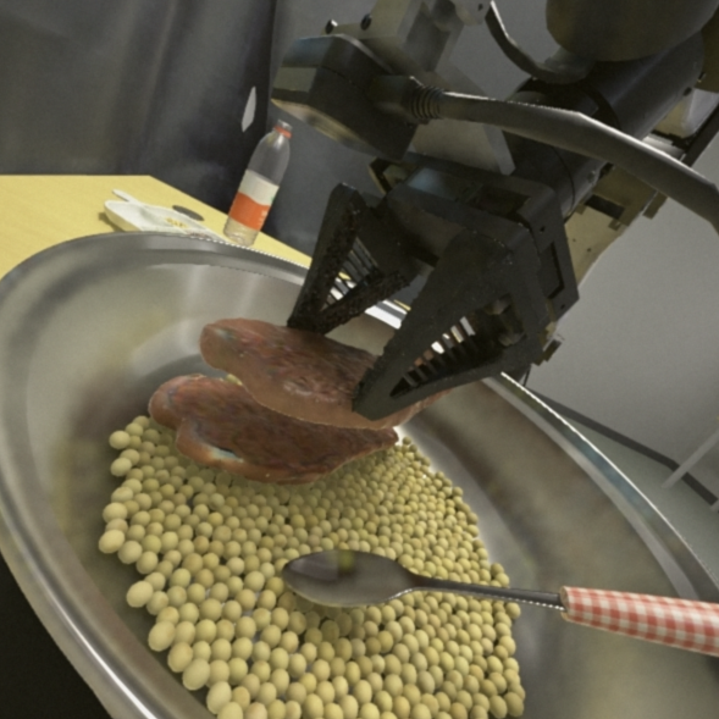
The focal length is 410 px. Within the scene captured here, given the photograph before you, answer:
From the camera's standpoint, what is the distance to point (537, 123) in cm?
9.1

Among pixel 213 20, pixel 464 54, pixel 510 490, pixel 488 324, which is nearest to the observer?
pixel 488 324

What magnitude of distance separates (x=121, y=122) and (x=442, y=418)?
904 millimetres

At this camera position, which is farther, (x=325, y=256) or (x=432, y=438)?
(x=432, y=438)

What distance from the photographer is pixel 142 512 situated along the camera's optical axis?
0.473 ft

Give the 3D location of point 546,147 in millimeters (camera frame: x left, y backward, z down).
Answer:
(-73, -158, -84)

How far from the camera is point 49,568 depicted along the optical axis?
0.055m

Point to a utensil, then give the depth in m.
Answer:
[385,582], 0.146 m

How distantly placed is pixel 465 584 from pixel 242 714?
0.076 meters

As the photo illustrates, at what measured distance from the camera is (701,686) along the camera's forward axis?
0.417ft

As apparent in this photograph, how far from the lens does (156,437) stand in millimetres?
175

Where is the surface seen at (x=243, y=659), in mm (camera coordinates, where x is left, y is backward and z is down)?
(35, -125, 91)

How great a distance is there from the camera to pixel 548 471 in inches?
9.60

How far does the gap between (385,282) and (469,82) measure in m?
0.109

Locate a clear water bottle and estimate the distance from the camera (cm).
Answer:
[249,225], 72.9 cm

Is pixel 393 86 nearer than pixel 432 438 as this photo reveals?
Yes

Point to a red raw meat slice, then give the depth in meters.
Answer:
[272, 354], 0.169 meters

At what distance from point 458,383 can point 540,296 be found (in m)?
0.047

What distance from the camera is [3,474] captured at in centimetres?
6.2

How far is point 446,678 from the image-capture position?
6.11 inches
